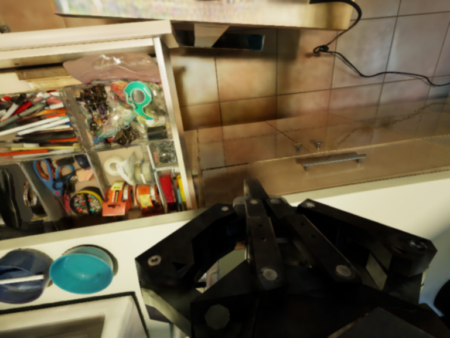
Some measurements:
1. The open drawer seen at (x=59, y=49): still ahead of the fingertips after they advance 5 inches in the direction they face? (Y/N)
Y.
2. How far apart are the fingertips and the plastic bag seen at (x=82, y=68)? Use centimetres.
About 44 centimetres.
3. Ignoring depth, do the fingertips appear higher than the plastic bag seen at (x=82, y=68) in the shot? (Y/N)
N.
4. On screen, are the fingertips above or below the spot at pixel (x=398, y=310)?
In the photo, the fingertips are above the spot at pixel (x=398, y=310).
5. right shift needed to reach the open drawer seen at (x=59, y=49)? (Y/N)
N.
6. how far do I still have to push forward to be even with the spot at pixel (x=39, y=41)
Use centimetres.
Around 25 centimetres to go.
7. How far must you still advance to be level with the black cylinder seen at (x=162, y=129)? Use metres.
0.38 metres in the pointing direction.
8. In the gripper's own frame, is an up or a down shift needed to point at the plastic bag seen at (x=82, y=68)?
It's up.
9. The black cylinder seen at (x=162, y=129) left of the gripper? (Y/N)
Y.
